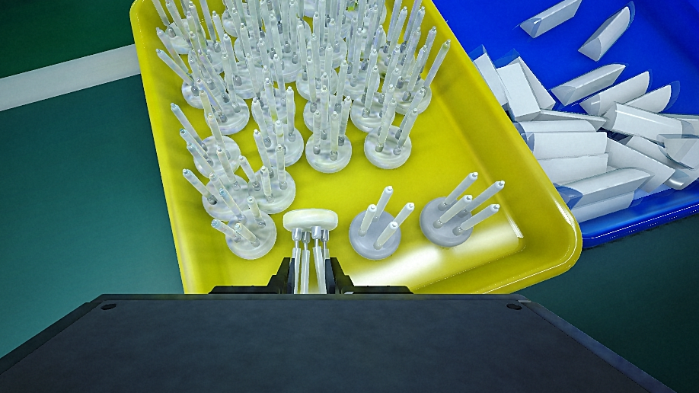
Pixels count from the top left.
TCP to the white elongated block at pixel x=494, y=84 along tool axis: 4.0 inches
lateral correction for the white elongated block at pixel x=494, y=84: right
